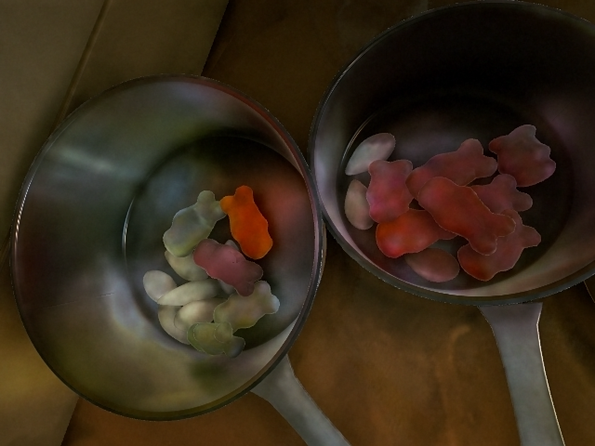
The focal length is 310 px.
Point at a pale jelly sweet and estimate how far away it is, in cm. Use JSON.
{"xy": [252, 308], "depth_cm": 10.2}
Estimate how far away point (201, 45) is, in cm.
13.3
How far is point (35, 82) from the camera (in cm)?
8.8
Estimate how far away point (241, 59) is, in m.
0.136
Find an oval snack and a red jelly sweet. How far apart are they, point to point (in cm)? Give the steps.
Oval snack: pixel (442, 270), depth ≈ 9.3 cm
Red jelly sweet: pixel (450, 198), depth ≈ 8.5 cm
Offset in the image plane ≈ 2.1 cm
Depth offset = 9.3 - 8.5 = 0.8 cm
Straight-line distance = sqrt(offset in the image plane^2 + depth offset^2) = sqrt(2.1^2 + 0.8^2) = 2.2 cm
